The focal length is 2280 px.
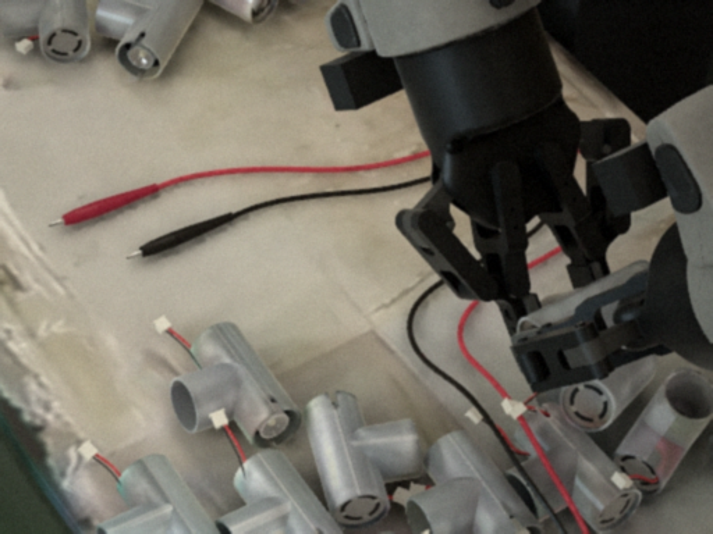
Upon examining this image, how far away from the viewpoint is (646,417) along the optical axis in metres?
1.260

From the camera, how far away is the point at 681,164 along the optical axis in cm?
94.7

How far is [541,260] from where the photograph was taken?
4.520 feet

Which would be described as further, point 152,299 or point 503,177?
point 152,299

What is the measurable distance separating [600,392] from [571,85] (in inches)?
12.09

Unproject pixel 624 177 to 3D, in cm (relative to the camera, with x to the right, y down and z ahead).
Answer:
(11.4, -3.8, 96.6)

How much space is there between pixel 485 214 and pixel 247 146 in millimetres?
345

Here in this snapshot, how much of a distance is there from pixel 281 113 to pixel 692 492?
0.380 metres

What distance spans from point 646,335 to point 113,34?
579mm

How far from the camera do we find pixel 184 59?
1495 millimetres

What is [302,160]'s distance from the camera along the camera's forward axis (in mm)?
1434

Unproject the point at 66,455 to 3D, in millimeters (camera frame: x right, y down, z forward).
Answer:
(-162, 105, 1271)

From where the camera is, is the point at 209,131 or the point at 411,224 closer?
the point at 411,224

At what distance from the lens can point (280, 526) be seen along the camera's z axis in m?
1.206

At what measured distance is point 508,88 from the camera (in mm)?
1098

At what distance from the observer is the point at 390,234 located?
1393mm

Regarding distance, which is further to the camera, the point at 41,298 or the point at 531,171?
the point at 41,298
